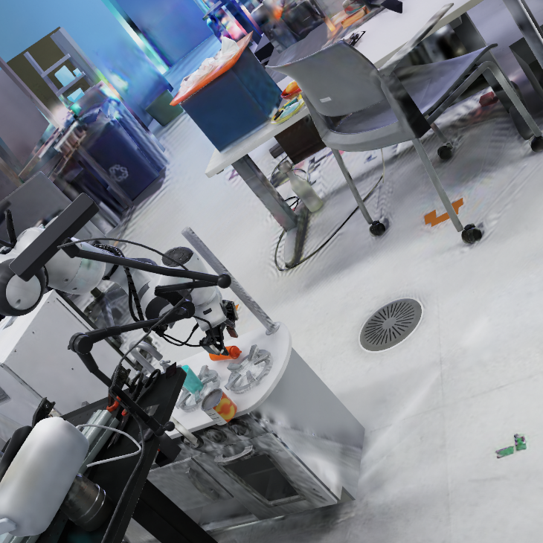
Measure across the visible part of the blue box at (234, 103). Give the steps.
Physical size ≈ 37.1 cm
Edge pixels: (202, 131), (269, 75)
Size in pixels = √((269 - 202)² + (131 - 75)²) = 87 px
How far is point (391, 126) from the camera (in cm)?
224.2
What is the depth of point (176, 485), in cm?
188.4
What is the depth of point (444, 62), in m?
2.46
